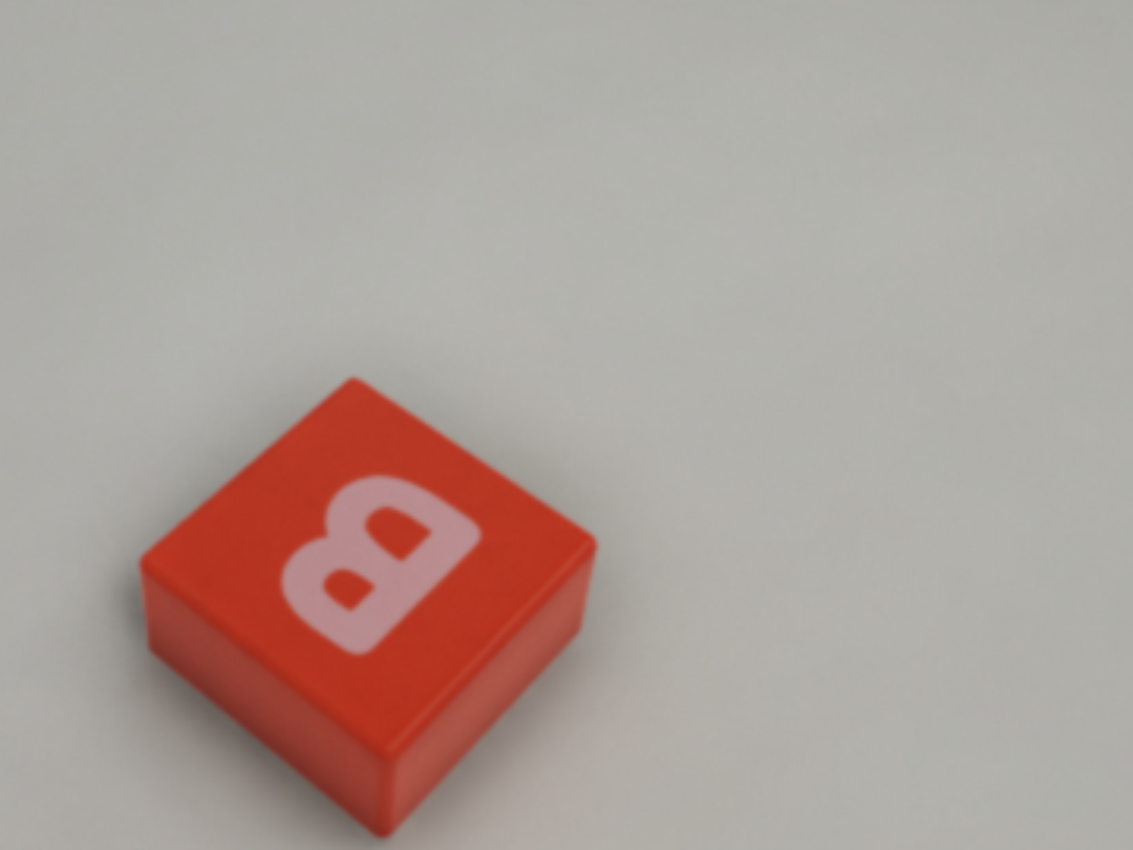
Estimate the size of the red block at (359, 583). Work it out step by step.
True span ≈ 3.2 cm
Endpoints: (231, 478), (509, 707)
Span in pixels = √((509 - 231)² + (707 - 478)²) = 360 px
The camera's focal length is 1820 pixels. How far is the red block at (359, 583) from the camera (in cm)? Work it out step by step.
Distance from the camera = focal length × true span / span in pixels = 1820 × 3.2 / 360 = 16.2 cm
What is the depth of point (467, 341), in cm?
19.9
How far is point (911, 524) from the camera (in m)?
0.182
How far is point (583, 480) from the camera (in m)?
0.186
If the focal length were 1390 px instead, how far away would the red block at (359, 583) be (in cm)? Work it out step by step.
Distance from the camera = focal length × true span / span in pixels = 1390 × 3.2 / 360 = 12.4 cm
